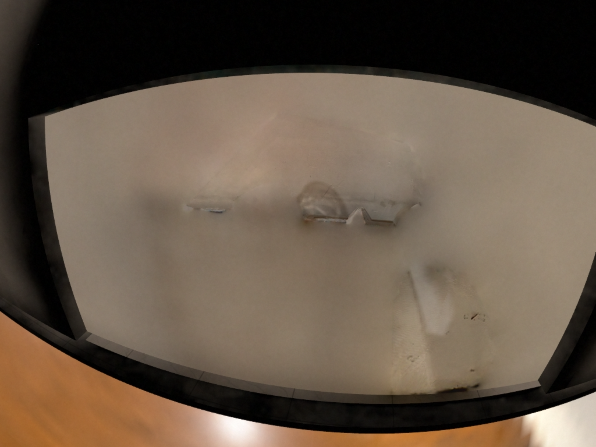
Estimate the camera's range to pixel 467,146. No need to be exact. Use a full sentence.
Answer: From where the picture was taken, pixel 467,146 is about 0.69 m away.
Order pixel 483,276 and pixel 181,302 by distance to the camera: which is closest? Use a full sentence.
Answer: From the camera's viewpoint, the closer of pixel 483,276 and pixel 181,302 is pixel 483,276.
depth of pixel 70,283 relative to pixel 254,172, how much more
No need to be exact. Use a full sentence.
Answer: The front-to-back separation from pixel 254,172 back to pixel 70,283 is 0.31 m.
